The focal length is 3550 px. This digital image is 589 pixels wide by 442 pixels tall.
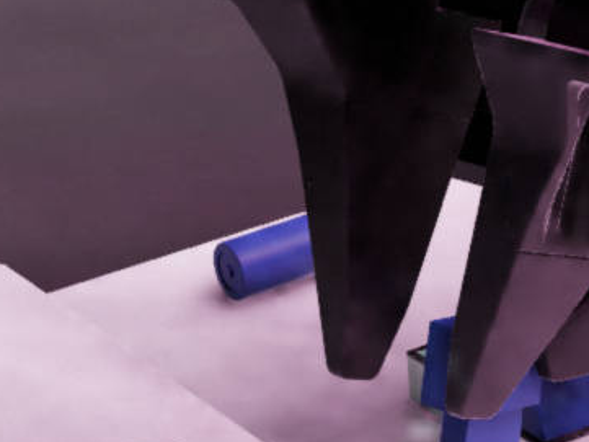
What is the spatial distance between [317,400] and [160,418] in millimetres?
48

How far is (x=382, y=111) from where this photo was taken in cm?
65.3

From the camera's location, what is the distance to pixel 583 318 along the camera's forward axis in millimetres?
667

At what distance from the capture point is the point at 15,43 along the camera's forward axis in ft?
3.528

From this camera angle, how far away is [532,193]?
618mm

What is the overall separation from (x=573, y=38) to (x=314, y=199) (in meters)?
0.066

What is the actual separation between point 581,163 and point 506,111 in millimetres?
21

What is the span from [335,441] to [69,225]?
0.535ft

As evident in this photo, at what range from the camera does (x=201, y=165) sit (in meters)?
0.976

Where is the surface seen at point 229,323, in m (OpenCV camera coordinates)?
(-0.016, 0.025, 0.867)

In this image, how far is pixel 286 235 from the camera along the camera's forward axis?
2.879ft

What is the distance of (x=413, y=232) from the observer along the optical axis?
663 mm

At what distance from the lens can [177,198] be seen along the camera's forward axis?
0.957 meters

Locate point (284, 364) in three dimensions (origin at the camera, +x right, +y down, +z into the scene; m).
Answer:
(-0.002, 0.034, 0.844)

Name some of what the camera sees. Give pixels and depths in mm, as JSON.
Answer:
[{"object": "blue cylinder", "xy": [283, 258], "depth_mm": 875}]
